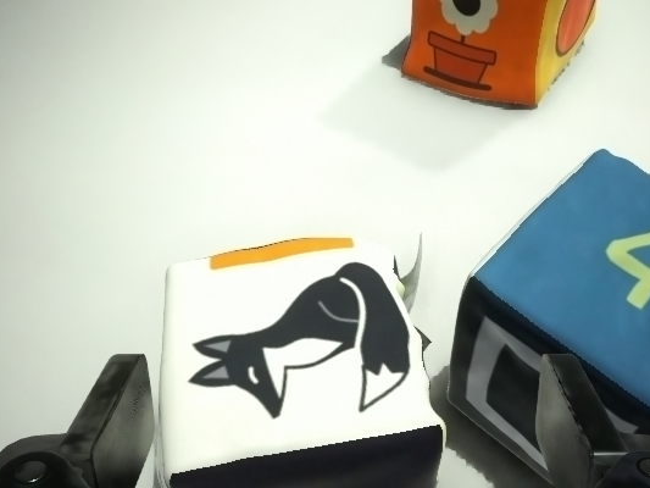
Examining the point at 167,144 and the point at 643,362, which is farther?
the point at 167,144

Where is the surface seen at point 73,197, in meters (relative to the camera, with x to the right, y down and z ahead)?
(-0.126, -0.024, 0.386)

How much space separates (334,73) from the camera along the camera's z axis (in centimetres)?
43.6

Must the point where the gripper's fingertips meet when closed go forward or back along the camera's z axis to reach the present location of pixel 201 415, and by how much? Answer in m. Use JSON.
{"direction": "forward", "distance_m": 0.031}

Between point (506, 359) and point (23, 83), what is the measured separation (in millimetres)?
337

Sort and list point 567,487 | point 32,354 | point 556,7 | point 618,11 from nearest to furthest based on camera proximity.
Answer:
point 567,487 → point 32,354 → point 556,7 → point 618,11

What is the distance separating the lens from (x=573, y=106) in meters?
0.40

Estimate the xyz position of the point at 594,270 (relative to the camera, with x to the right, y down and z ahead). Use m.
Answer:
(0.083, 0.008, 0.233)

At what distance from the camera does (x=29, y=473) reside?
0.12 meters

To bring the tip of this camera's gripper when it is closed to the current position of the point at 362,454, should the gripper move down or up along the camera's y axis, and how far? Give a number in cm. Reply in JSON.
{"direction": "down", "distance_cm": 2.9}

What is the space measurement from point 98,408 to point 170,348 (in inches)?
3.33

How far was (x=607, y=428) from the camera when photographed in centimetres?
13.4

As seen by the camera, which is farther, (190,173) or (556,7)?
(190,173)

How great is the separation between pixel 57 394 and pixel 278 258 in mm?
127

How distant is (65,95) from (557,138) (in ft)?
0.90

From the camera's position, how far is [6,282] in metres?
0.35

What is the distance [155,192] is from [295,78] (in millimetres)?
109

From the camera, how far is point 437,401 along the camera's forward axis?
0.30 meters

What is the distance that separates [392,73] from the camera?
43.2 centimetres

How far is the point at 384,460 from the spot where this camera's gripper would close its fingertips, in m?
0.04

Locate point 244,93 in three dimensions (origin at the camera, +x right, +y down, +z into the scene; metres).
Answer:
(-0.045, -0.084, 0.430)

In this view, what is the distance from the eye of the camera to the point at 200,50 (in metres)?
0.46

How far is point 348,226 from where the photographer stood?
0.36 m

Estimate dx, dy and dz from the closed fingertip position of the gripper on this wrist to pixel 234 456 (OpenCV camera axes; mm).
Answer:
(-28, 29, 22)

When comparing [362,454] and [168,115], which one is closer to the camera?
[362,454]

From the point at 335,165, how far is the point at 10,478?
0.928 feet

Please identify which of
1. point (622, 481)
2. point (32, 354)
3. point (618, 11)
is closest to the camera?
point (622, 481)
